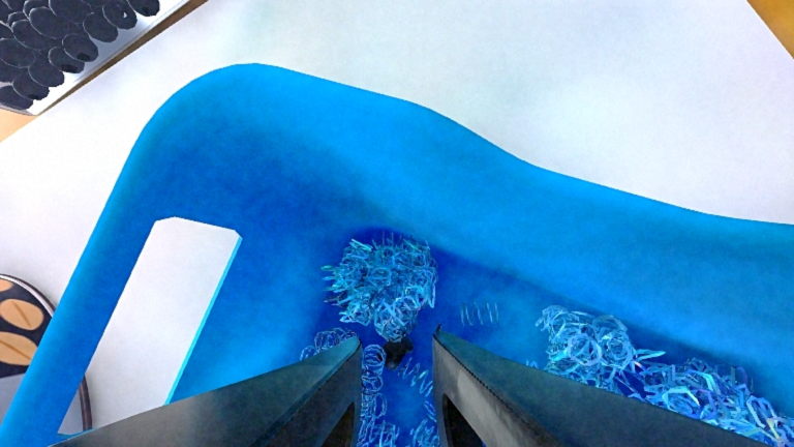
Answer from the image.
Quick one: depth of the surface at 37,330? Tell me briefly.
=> 140 mm.
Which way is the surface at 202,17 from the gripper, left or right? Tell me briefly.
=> My answer: left.
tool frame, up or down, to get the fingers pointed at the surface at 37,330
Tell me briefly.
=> The gripper should go down.
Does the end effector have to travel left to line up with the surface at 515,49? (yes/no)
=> no
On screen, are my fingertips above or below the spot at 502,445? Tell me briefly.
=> The fingertips appear above the spot at 502,445 in the 2D image.
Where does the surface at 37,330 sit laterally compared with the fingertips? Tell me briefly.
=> Approximately 162 mm left.
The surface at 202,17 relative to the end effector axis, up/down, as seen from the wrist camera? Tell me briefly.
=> Looks like 131 mm up.
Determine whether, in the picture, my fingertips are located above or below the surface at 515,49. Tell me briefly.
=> In the picture, the fingertips are below the surface at 515,49.
